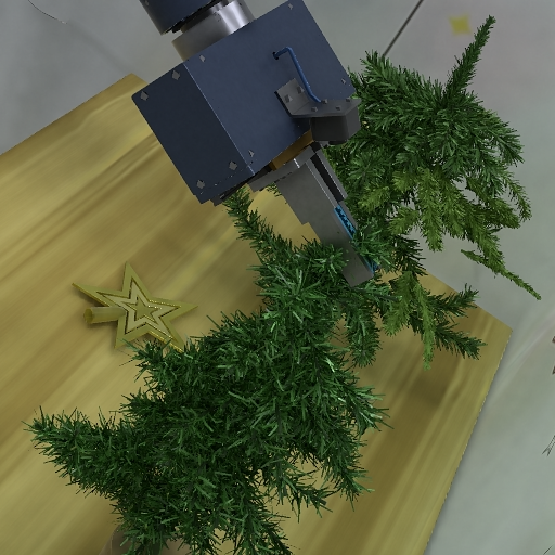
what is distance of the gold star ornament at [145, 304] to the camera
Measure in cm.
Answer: approx. 130.3 cm
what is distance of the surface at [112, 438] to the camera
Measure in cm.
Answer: approx. 90.9 cm
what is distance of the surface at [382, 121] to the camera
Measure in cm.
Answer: approx. 124.9 cm
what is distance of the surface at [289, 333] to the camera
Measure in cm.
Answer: approx. 80.9 cm
